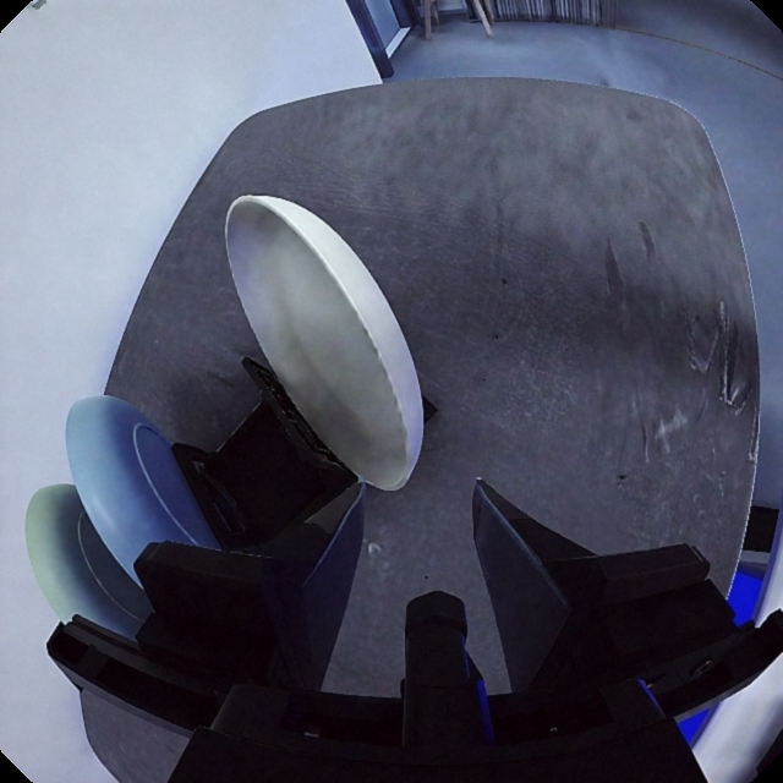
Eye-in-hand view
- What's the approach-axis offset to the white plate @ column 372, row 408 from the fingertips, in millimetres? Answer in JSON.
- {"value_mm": 108}
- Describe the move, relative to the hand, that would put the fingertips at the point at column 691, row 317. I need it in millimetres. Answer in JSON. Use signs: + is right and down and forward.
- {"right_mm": 235, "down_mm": -63, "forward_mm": 136}
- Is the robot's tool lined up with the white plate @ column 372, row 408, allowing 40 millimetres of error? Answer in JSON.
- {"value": true}
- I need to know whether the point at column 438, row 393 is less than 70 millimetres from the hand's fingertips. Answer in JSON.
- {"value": false}
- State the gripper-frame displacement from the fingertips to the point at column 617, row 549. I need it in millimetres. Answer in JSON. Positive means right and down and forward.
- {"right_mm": 150, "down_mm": 98, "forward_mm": 62}
